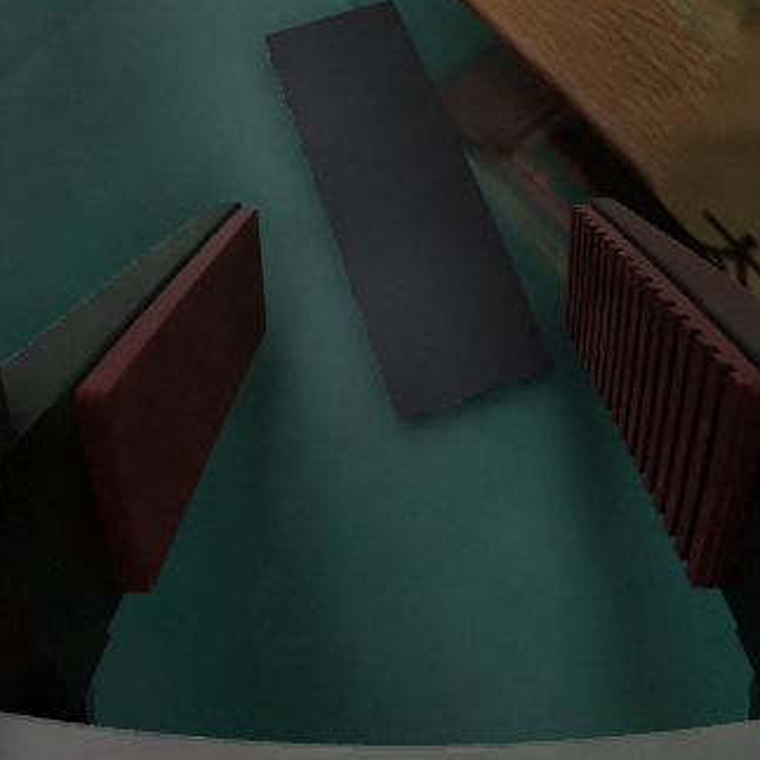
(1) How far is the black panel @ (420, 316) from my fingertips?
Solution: 1.9 centimeters
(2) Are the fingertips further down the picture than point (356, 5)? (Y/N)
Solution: Y
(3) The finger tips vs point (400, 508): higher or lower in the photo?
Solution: Higher
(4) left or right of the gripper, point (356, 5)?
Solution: Left
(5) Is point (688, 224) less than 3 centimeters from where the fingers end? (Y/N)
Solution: N
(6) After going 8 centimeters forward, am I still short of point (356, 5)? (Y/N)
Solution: N
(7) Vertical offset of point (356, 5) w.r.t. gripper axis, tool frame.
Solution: Up by 4.6 centimeters
